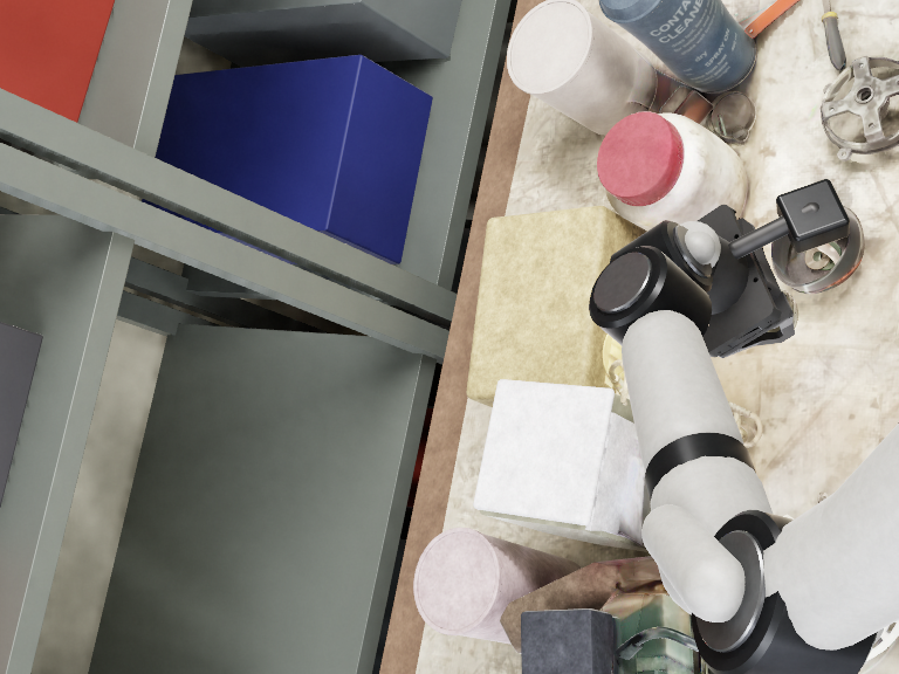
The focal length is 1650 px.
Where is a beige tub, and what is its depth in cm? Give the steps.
Position in the image: (585, 70)
Edges: (551, 106), (612, 30)
Span in the image = √((612 − 551)² + (106 − 30)²) = 97 px
Actual span ≈ 8.9 cm
Depth = focal length × actual span ÷ span in the image = 1650 × 8.9 ÷ 97 = 151.4 cm
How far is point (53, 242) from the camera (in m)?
1.44
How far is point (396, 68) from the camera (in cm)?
183.9
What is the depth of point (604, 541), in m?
1.37
